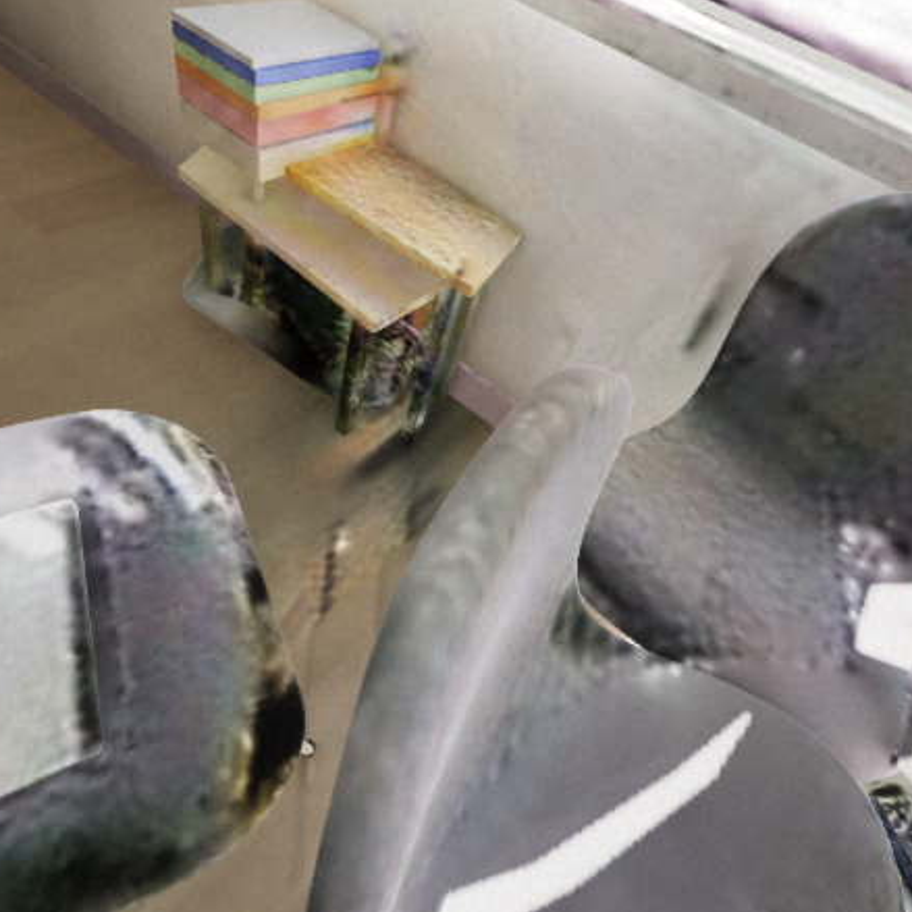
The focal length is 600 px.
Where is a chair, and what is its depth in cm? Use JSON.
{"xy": [802, 447], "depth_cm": 83.2}
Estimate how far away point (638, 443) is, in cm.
80.8
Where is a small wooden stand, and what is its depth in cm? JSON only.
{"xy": [358, 237], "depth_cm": 119.2}
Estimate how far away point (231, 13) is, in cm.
99.9
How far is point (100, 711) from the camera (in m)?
0.487
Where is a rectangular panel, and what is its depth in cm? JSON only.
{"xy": [7, 721], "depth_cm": 44.8}
